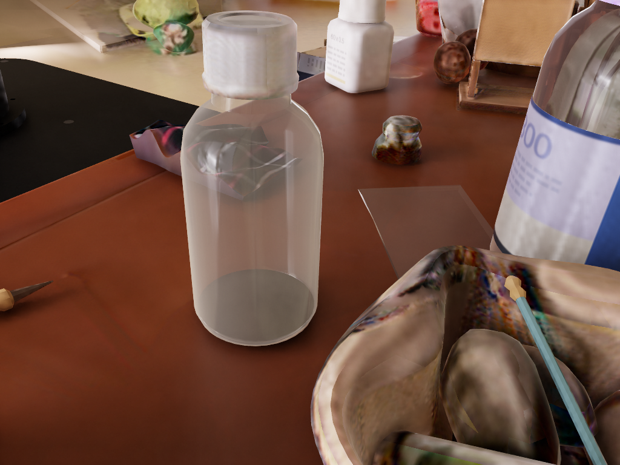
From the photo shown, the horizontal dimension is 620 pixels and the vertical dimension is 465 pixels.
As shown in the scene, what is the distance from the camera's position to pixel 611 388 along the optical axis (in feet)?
0.544

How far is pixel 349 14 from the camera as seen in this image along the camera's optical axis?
1.429 feet

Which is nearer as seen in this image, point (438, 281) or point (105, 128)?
point (438, 281)

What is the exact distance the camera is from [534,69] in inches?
20.31

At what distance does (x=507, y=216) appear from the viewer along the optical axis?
0.233m

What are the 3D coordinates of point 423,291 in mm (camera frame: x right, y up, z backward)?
(32, -16, -163)

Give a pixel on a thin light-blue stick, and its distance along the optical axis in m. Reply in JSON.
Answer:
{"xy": [513, 287], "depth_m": 0.165}

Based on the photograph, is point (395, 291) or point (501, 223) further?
point (501, 223)

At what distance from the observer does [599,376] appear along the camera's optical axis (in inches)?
6.48

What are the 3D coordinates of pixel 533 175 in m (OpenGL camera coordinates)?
(0.082, 0.021, -0.214)

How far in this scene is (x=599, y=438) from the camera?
15.1cm

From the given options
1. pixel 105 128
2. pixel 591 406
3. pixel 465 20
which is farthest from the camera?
pixel 105 128

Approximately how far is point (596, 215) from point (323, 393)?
0.421 ft

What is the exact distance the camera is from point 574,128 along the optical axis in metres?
0.195

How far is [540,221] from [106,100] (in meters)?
0.719

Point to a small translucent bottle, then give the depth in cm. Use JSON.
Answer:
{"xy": [268, 283], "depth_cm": 18.9}

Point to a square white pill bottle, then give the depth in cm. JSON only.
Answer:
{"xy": [366, 62], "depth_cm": 44.6}

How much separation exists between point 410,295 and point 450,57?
357 mm

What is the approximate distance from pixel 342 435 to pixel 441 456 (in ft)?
0.099

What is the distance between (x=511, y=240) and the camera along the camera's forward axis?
230 mm
